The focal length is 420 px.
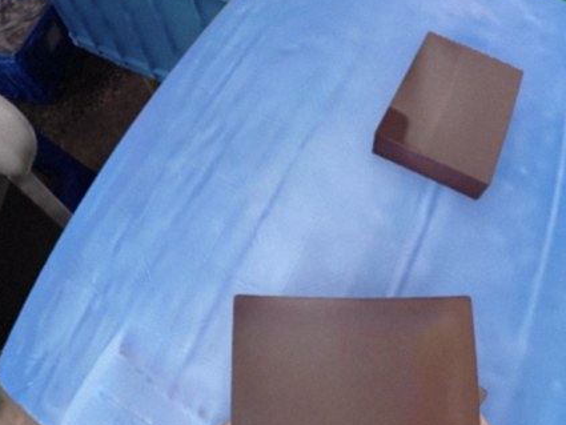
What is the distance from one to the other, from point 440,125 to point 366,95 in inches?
2.49

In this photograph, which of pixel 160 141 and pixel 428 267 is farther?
pixel 160 141

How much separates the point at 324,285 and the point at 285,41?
0.600ft

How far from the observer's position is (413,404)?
11.4 cm

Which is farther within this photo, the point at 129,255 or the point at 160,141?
the point at 160,141

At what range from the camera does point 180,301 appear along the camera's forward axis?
0.235 metres

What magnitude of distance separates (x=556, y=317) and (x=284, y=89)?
22.9cm

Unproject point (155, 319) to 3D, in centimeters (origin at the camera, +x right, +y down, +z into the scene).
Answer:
(-7.4, 6.2, 23.3)

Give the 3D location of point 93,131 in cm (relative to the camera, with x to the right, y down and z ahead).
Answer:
(-70.2, -28.3, 143.5)

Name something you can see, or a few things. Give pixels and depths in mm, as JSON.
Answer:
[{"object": "sanding sponge", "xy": [422, 136], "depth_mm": 228}]

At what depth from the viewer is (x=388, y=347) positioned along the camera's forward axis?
0.121 metres

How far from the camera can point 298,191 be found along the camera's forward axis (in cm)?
25.3

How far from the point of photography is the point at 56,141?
1439 millimetres

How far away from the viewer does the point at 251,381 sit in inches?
4.81

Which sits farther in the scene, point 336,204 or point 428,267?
point 336,204

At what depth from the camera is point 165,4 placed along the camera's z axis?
19.24 inches

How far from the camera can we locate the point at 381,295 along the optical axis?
0.737 feet

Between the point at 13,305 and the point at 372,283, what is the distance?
0.338m
